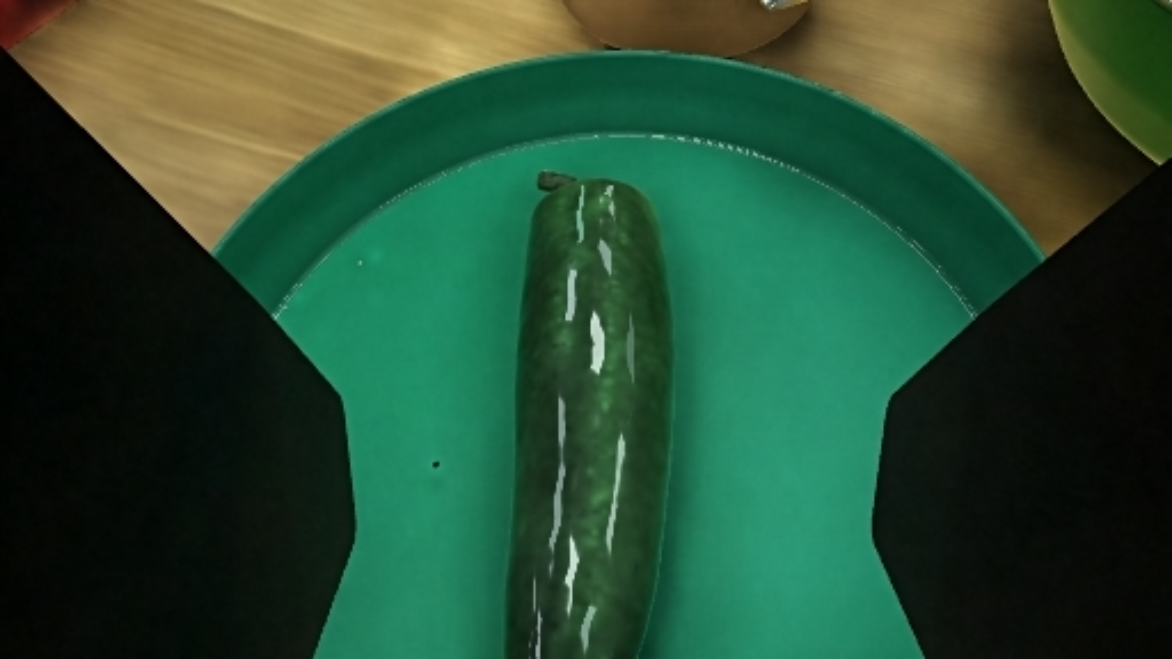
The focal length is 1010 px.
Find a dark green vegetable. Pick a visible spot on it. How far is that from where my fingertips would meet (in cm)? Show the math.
Where the fingertips would meet: pixel (613, 460), depth ≈ 7.3 cm
Dark green vegetable: pixel (557, 543), depth ≈ 16.9 cm
Forward = object depth - fingertip depth = 16.9 - 7.3 = 9.6 cm
Right of the fingertips ≈ -0.7 cm
Down from the fingertips ≈ 2.6 cm
Straight-line distance = √(forward² + right² + down²) = √(9.6² + (-0.7)² + 2.6²) = 10.0 cm
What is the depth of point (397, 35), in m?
0.277
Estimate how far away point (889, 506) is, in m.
0.070
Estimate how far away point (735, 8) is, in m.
0.251
